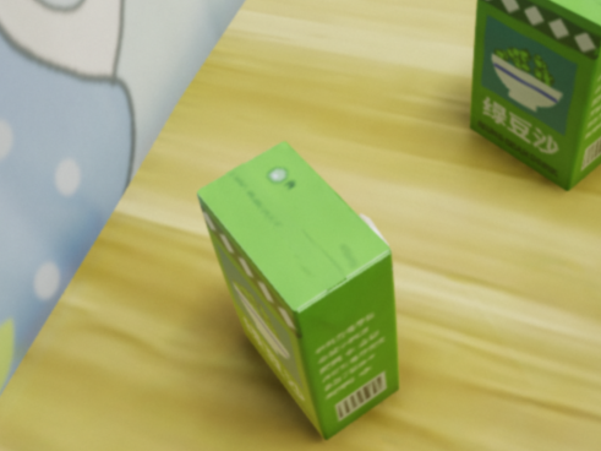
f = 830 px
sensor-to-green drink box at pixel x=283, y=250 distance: 11 in
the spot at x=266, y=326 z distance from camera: 12 in
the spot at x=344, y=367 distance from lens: 12 in
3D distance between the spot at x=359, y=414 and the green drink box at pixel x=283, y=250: 4 in
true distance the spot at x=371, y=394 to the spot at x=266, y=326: 2 in
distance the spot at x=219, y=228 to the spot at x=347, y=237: 2 in
